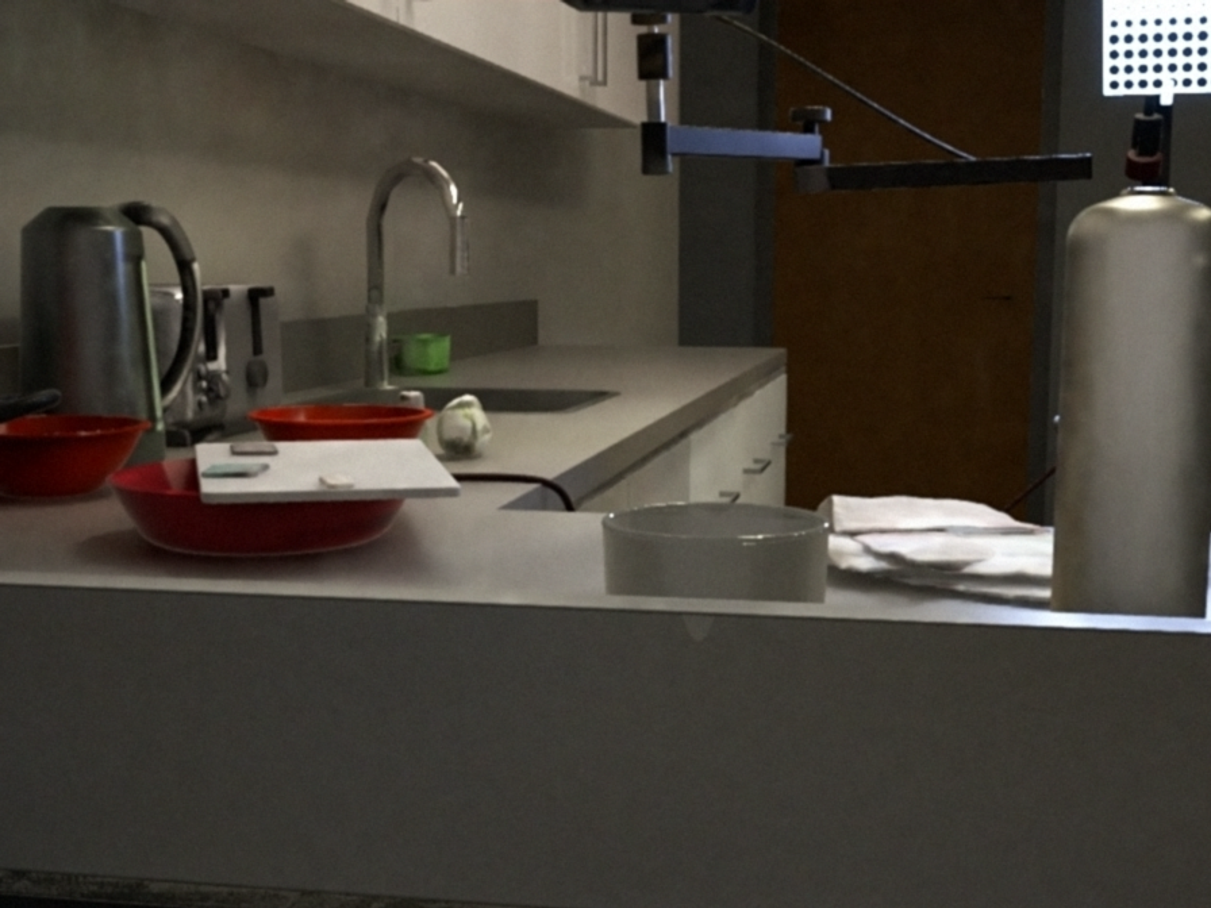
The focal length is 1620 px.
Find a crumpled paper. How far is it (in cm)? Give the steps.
Location: (471, 420)
Edge pixels: (450, 402), (473, 455)
Apparent size = √((473 − 450)² + (455 − 402)²) = 58 px
Real size ≈ 5.8 cm
Distance from the camera = focal length × real size / apparent size = 1620 × 5.8 / 58 = 162.0 cm
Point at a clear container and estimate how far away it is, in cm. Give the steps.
Location: (783, 542)
Edge pixels: (602, 546), (828, 555)
Apparent size = √((828 − 602)² + (555 − 546)²) = 226 px
Real size ≈ 6.9 cm
Distance from the camera = focal length × real size / apparent size = 1620 × 6.9 / 226 = 49.5 cm
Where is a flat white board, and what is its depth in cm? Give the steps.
Location: (273, 461)
Edge pixels: (197, 473), (444, 467)
Apparent size = √((444 − 197)² + (473 − 467)²) = 247 px
Real size ≈ 16.7 cm
Distance from the camera = focal length × real size / apparent size = 1620 × 16.7 / 247 = 109.5 cm
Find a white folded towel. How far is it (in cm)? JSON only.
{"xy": [869, 545], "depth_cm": 101.8}
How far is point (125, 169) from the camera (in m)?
1.959
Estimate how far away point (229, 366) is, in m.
1.780
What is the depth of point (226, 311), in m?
1.769
